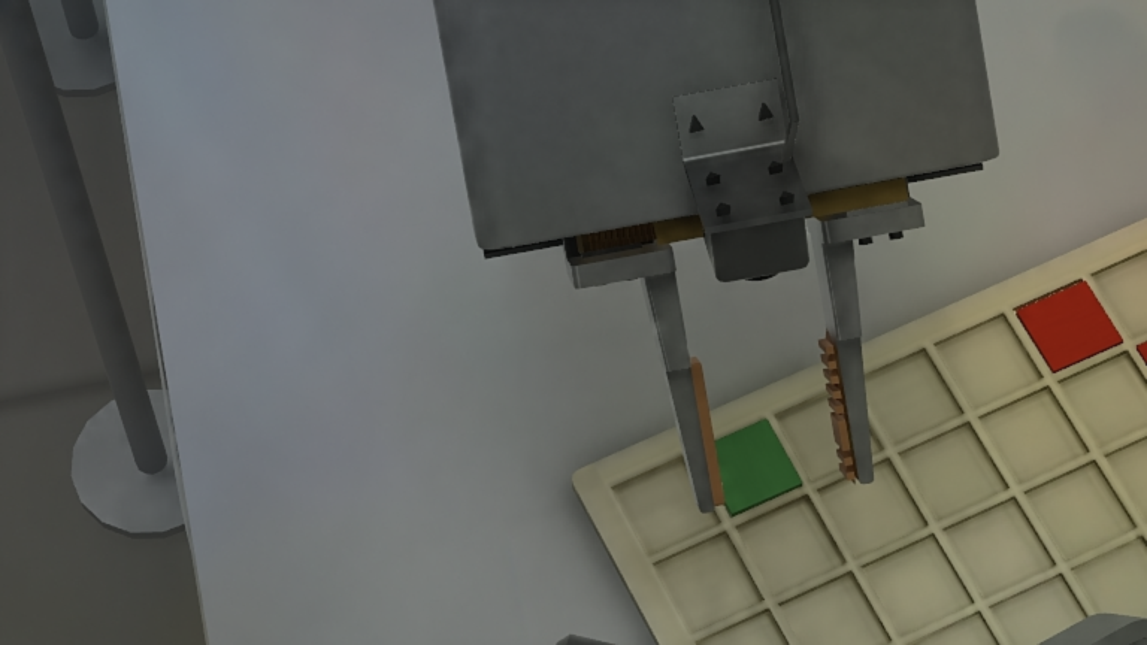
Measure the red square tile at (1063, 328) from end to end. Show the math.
Physical span ≈ 2.5 cm
Edges: (1033, 342), (1104, 311)
Span in the image = √((1104 - 1033)² + (342 - 311)²) = 77 px
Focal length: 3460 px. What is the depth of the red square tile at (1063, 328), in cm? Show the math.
Depth = focal length × physical span / span in the image = 3460 × 2.5 / 77 = 112.3 cm
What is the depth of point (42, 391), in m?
1.944
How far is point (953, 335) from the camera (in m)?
1.093
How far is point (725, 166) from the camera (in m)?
0.877
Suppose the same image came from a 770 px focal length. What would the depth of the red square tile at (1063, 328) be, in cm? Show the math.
Depth = focal length × physical span / span in the image = 770 × 2.5 / 77 = 25.0 cm
